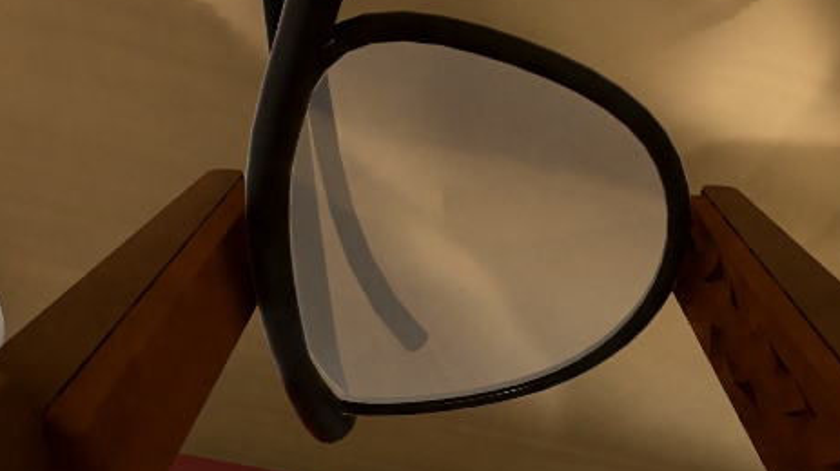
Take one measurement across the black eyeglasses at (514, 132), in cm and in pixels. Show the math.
Real span ~ 3.9 cm
Edges: (250, 136), (667, 130)
Span in the image = sqrt((667 - 250)**2 + (136 - 130)**2) = 417 px
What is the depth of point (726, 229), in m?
0.06
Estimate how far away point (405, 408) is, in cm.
7.7
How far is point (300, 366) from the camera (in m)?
0.07
